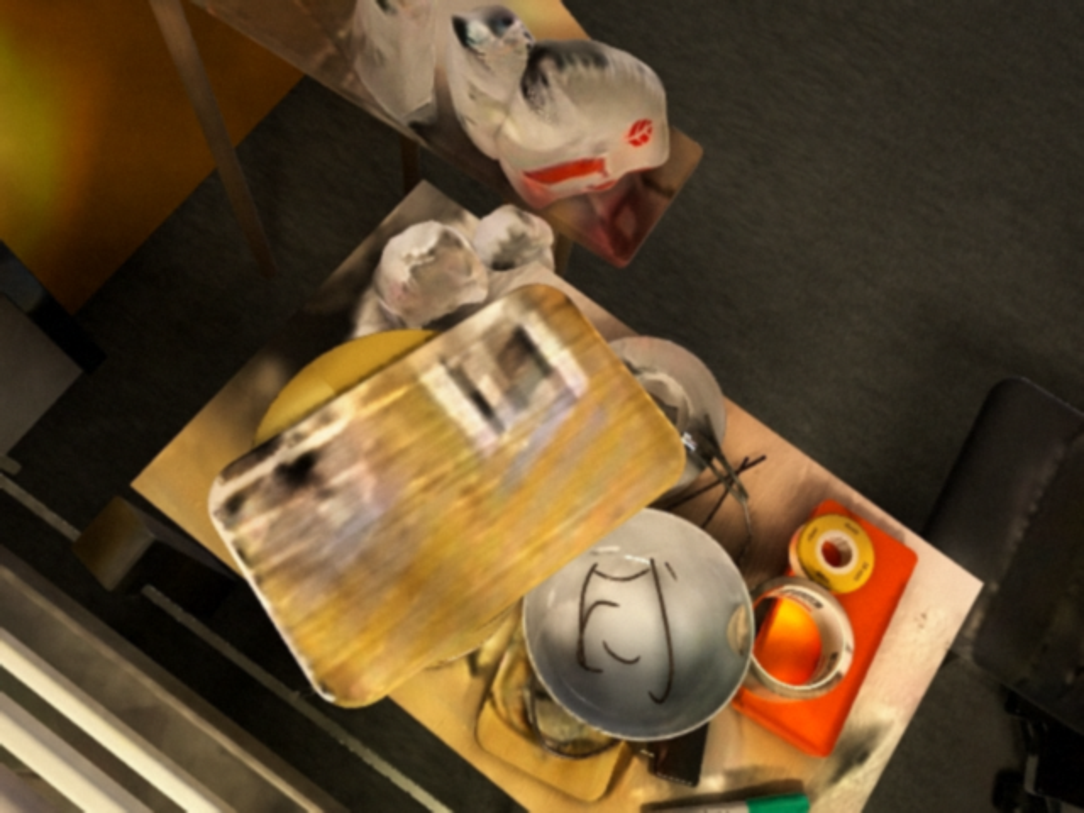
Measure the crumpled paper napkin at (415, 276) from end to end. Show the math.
Physical size: about 10.1 cm
Edges: (376, 293), (477, 251)
Size in pixels = sqrt((477 - 376)^2 + (293 - 251)^2) = 109 px
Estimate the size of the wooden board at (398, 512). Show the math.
Physical size: about 23.9 cm
Edges: (266, 609), (616, 355)
Size in pixels = sqrt((616 - 266)^2 + (609 - 355)^2) = 432 px
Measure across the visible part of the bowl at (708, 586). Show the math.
Physical size: about 17.8 cm
Edges: (555, 701), (738, 569)
Size in pixels = sqrt((738 - 555)^2 + (701 - 569)^2) = 226 px
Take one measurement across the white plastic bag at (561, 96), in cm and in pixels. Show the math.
Physical size: about 21.6 cm
Edges: (457, 117), (658, 77)
Size in pixels = sqrt((658 - 457)^2 + (117 - 77)^2) = 205 px
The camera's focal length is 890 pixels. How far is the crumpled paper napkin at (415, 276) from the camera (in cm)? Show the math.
Depth = focal length * physical size / size in pixels = 890 * 10.1 / 109 = 82.5 cm
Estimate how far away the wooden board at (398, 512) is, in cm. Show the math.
Depth = focal length * physical size / size in pixels = 890 * 23.9 / 432 = 49.2 cm
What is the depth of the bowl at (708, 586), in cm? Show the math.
Depth = focal length * physical size / size in pixels = 890 * 17.8 / 226 = 70.1 cm
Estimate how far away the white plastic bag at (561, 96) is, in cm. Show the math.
Depth = focal length * physical size / size in pixels = 890 * 21.6 / 205 = 93.8 cm
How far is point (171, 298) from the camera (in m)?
1.799
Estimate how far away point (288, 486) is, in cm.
48.4
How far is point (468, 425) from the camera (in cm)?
50.5
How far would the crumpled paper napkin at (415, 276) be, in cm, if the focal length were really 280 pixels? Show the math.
Depth = focal length * physical size / size in pixels = 280 * 10.1 / 109 = 25.9 cm
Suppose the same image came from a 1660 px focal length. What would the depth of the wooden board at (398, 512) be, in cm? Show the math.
Depth = focal length * physical size / size in pixels = 1660 * 23.9 / 432 = 91.8 cm
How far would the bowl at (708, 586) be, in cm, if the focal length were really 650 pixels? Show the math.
Depth = focal length * physical size / size in pixels = 650 * 17.8 / 226 = 51.2 cm
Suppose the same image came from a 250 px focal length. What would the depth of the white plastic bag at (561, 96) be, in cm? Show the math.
Depth = focal length * physical size / size in pixels = 250 * 21.6 / 205 = 26.3 cm
